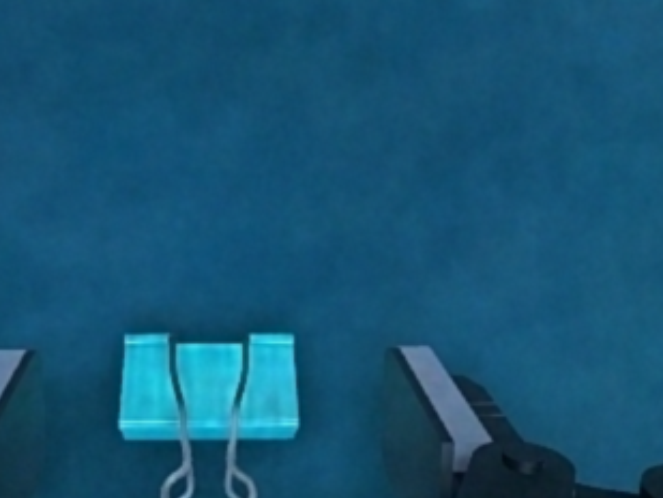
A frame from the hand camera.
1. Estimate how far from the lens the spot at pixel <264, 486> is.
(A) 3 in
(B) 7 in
(B)
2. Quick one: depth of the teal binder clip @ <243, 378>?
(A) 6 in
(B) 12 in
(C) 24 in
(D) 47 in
(A)
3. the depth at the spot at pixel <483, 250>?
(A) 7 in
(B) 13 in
(A)
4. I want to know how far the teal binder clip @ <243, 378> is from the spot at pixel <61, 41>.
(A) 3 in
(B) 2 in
(A)
